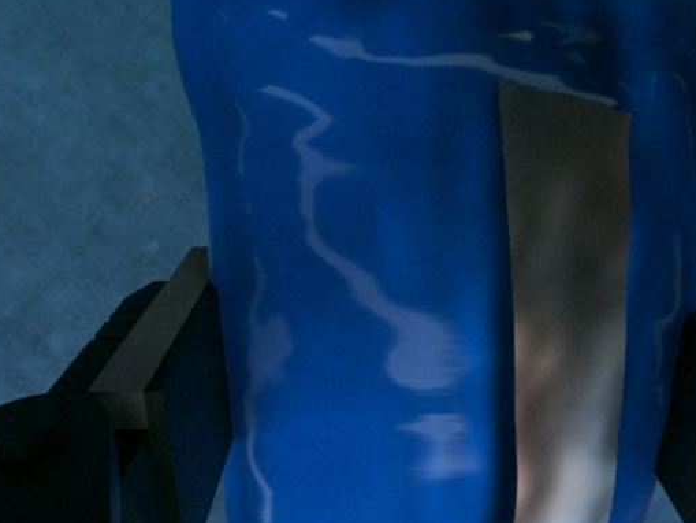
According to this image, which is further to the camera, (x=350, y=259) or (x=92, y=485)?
(x=350, y=259)

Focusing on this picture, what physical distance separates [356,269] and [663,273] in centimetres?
3.2

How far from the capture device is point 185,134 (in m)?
0.178

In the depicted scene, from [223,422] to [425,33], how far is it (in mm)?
51

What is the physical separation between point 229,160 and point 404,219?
19 mm

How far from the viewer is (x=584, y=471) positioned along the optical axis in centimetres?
7.1

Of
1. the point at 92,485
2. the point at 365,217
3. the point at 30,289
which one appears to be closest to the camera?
the point at 92,485

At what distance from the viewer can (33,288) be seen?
0.657 feet

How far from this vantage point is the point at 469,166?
6.1 centimetres

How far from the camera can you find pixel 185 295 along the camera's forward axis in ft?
0.241

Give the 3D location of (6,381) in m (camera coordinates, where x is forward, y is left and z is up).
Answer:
(0.216, 0.114, -0.040)

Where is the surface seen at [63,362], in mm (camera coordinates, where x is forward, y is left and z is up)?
(212, 94, -33)

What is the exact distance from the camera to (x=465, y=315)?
6.7 centimetres

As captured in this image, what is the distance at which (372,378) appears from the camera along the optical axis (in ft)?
0.237

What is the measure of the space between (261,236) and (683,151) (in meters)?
0.044

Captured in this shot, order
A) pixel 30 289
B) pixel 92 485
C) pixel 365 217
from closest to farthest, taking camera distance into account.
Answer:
pixel 92 485 → pixel 365 217 → pixel 30 289

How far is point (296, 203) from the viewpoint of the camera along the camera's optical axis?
65 mm

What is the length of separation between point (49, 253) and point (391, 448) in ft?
0.509

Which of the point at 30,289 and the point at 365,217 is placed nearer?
the point at 365,217

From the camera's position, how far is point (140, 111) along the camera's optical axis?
17.5cm

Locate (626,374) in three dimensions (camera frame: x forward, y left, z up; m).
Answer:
(0.068, -0.031, -0.013)

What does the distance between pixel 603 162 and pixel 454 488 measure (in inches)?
1.70

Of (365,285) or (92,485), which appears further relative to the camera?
(365,285)
